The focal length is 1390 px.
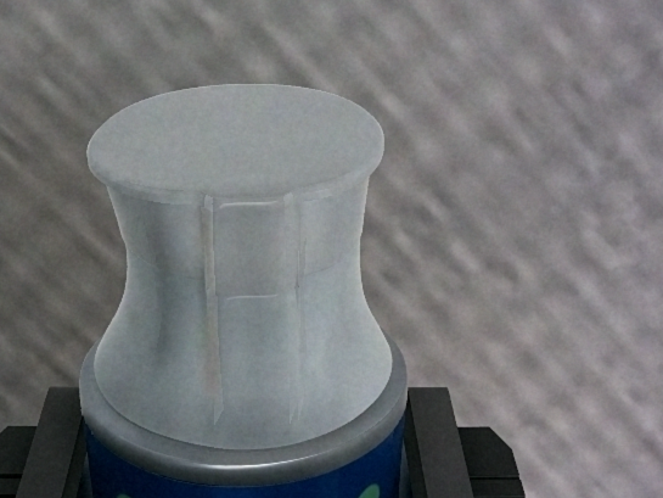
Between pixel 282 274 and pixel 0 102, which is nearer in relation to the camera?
pixel 282 274

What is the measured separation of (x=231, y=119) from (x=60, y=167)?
0.137m

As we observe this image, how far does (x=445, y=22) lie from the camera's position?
0.267 meters

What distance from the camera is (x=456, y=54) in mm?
270

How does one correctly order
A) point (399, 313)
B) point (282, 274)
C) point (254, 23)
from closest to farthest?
point (282, 274) → point (254, 23) → point (399, 313)

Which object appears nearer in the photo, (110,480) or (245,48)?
(110,480)

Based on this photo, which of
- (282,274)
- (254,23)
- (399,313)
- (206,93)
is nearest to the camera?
(282,274)

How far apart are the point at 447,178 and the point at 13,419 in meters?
0.108

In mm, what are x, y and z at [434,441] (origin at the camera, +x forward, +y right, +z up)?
(161, 12, -22)

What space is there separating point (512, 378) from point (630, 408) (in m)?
0.027

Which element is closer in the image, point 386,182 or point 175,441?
point 175,441

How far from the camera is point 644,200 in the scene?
0.932ft

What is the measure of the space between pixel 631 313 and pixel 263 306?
17.6 cm

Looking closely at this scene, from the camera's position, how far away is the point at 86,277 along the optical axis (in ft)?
0.941

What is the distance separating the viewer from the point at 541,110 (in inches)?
10.83

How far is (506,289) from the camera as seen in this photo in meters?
0.291

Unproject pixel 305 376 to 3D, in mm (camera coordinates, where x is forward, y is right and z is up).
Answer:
(142, -3, -13)

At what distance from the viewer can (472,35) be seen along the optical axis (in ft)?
0.880

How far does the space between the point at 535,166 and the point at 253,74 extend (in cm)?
5.9

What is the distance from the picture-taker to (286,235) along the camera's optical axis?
132 millimetres

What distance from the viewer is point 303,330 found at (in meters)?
0.140

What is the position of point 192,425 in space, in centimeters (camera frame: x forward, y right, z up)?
(14.1, -1.4, -1.8)
